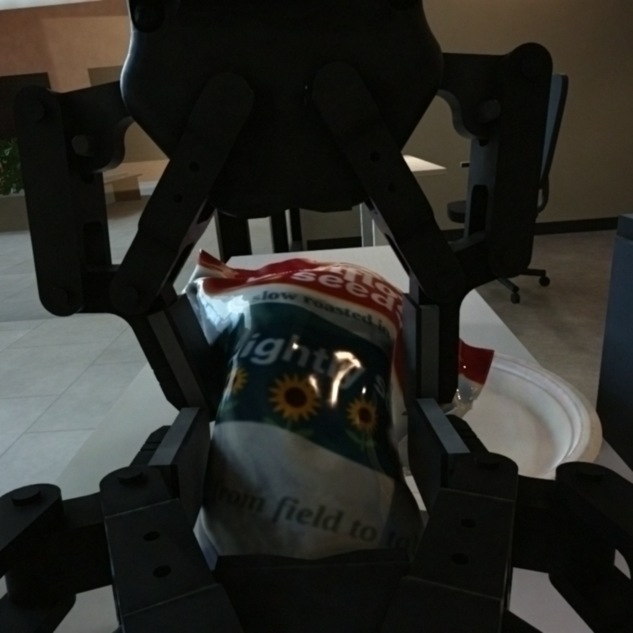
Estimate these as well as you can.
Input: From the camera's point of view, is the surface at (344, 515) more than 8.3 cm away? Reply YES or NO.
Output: YES
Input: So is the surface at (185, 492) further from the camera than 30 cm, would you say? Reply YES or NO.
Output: NO
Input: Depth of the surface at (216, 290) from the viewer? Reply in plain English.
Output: The depth of the surface at (216, 290) is 18.3 cm.
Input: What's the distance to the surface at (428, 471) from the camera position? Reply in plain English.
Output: The picture puts the surface at (428, 471) at a depth of 13.1 cm.
